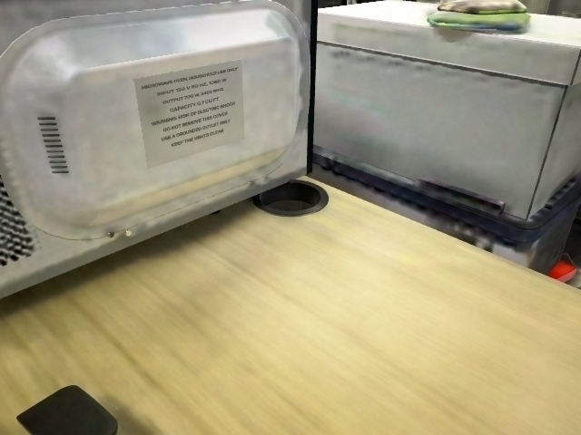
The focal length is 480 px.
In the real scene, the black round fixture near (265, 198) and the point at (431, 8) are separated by 46.8 centimetres, point to point.
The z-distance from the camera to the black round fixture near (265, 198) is 62.4 centimetres.
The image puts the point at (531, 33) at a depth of 61.7 centimetres.
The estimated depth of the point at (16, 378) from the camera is 35.5 centimetres.
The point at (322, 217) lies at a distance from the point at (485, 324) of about 21.7 centimetres.
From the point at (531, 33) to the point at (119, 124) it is 52.9 centimetres.
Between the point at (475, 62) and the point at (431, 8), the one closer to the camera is the point at (475, 62).
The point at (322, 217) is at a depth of 55.8 centimetres.
